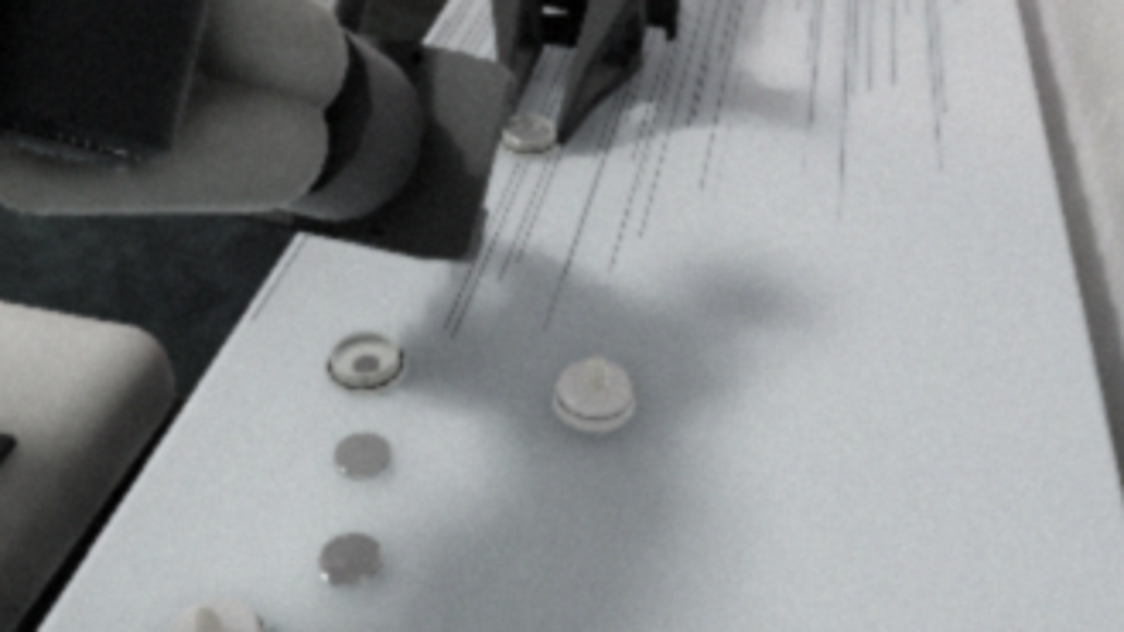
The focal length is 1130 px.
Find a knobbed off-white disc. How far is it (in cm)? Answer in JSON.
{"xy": [596, 394], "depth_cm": 40.5}
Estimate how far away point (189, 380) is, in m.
1.03
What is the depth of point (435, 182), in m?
0.35
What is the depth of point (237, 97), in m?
0.29
